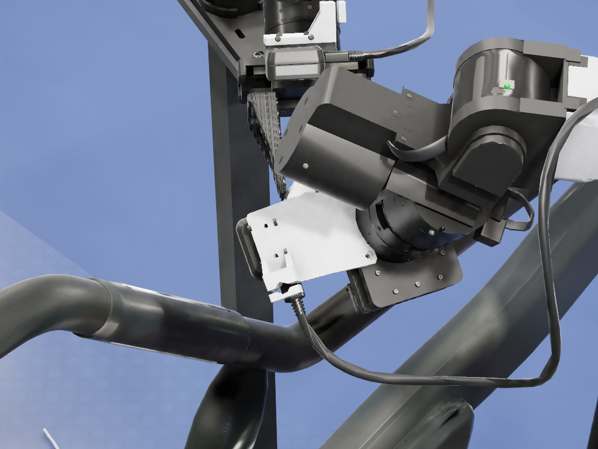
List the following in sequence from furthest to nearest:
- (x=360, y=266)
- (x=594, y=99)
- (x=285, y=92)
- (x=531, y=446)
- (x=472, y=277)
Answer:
1. (x=472, y=277)
2. (x=531, y=446)
3. (x=285, y=92)
4. (x=360, y=266)
5. (x=594, y=99)

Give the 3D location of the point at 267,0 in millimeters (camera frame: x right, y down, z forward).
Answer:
(-24, -170, 1718)

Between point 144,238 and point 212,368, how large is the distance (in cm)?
29.9

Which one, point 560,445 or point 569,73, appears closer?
point 569,73

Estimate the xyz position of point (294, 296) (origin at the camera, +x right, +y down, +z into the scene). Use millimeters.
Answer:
(-3, 45, 1429)

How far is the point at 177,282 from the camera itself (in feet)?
11.082

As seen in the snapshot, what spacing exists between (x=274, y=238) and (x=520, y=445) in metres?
1.761

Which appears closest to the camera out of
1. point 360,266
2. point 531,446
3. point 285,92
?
point 360,266

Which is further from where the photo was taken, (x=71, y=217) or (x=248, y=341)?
(x=71, y=217)

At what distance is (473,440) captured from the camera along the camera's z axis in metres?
3.133

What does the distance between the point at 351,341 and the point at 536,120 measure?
2.016 metres

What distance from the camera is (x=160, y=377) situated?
323.1cm

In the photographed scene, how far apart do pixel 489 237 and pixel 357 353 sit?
1.922 m

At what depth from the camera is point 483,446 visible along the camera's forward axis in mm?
3125

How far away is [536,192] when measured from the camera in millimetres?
2009

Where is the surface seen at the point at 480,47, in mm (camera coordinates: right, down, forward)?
(107, -104, 1322)

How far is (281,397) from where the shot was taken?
319.8 centimetres

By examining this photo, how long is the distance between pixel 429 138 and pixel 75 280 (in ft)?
1.055

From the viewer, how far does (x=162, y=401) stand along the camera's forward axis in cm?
319.6

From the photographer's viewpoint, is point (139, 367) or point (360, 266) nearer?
point (360, 266)

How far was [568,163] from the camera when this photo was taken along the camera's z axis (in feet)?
4.265

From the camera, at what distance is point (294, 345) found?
1810 mm

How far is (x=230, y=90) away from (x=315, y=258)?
0.773 metres
